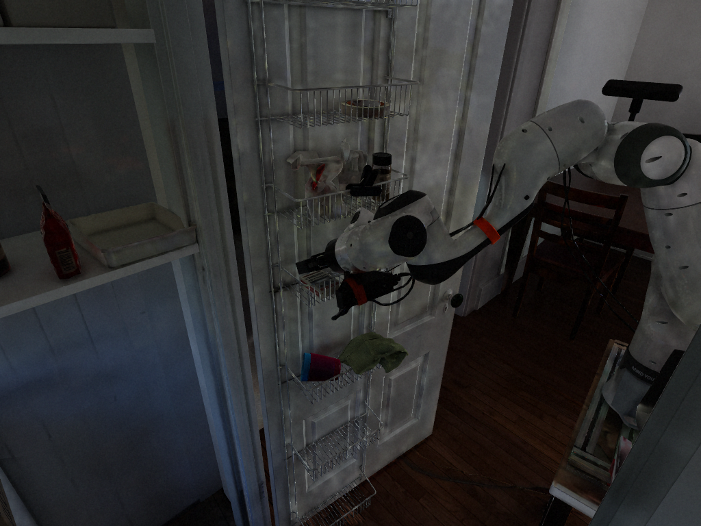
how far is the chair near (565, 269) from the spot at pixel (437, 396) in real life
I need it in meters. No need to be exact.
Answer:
It comes to 1.21 m.
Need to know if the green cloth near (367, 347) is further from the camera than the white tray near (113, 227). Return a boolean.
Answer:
True
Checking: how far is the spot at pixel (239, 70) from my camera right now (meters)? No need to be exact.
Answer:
0.72 m from the camera.
